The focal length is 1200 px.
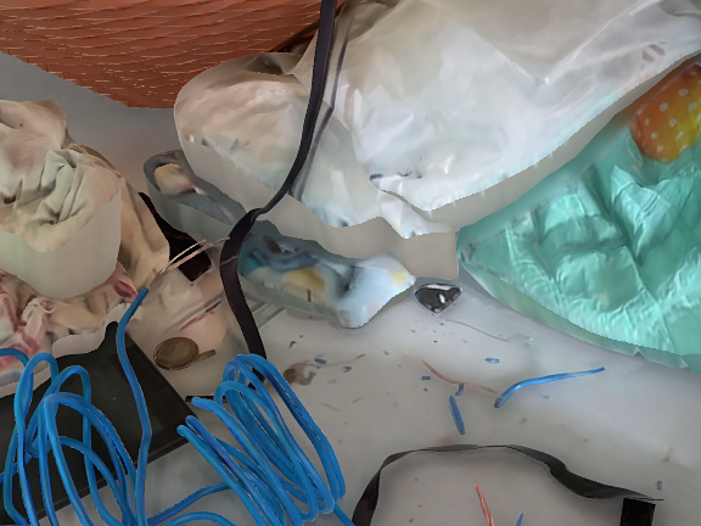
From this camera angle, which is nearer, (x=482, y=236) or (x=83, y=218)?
(x=83, y=218)

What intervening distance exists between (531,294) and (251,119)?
0.175m

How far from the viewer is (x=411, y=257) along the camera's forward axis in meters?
0.654

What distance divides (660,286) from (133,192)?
0.303 metres

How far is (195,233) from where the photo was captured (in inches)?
28.74

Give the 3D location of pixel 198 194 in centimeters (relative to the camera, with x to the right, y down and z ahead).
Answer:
(-8.8, -4.0, 69.6)

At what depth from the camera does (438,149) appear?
0.615m

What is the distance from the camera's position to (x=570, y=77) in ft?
1.979

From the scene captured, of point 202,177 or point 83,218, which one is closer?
point 83,218

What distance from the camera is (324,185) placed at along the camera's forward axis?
631 millimetres

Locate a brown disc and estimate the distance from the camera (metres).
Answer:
(170, 347), 0.656 metres

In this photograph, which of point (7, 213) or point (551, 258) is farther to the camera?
point (551, 258)

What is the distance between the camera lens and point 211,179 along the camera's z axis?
69.5 cm

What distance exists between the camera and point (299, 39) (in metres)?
0.696

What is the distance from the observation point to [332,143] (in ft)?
2.071

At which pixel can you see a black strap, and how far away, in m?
[234, 248], 0.662 m

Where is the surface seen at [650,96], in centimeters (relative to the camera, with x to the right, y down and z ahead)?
(15.4, -8.5, 62.2)

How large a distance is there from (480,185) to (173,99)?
0.281 m

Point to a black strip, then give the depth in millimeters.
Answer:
[633, 508], 553 millimeters
